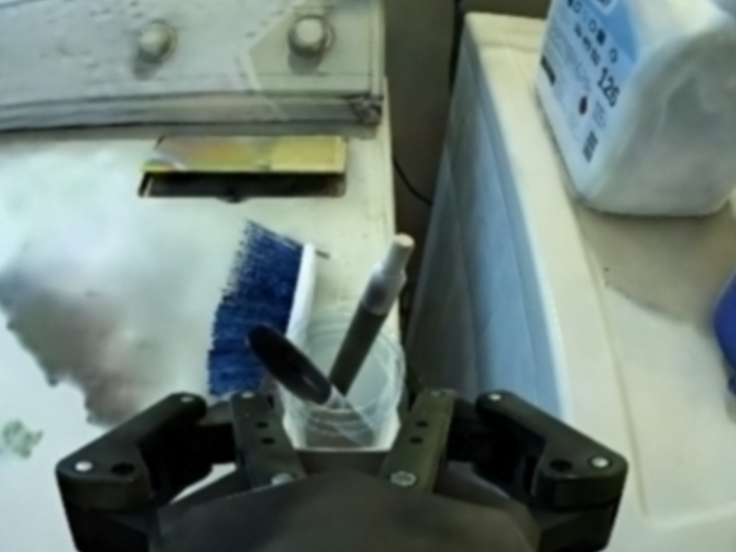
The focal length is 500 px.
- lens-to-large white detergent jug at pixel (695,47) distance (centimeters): 25.0
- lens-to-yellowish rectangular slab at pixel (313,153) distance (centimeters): 50.8
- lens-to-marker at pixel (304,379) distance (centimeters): 14.8
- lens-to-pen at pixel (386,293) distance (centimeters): 15.0
